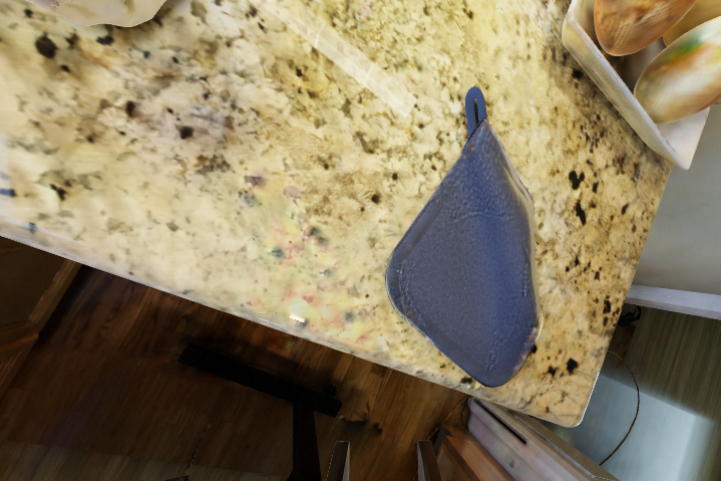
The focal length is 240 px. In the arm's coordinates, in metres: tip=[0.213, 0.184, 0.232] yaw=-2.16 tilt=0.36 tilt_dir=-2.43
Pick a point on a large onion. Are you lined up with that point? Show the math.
Large onion: pixel (714, 63)
Spot straight below the gripper: (328, 324)
Error right in the image ≈ 0.325 m
Error up in the image ≈ 0.284 m
Image right, in the arm's axes = (cos(yaw), sin(yaw)) = (cos(-2.16), sin(-2.16)) = (-0.556, -0.831)
Image up, in the arm's axes = (-sin(yaw), cos(yaw)) = (0.831, -0.556)
Move = error right × image right + error up × image up = 0.325 × (-0.556, -0.831) + 0.284 × (0.831, -0.556) = (0.055, -0.428) m
New position = tip + move = (0.213, 0.184) + (0.055, -0.428) = (0.268, -0.244) m
Distance to move = √(0.055² + (-0.428)²) = 0.432 m
Lined up (within 0.02 m)? 0.432 ≥ 0.02, so no
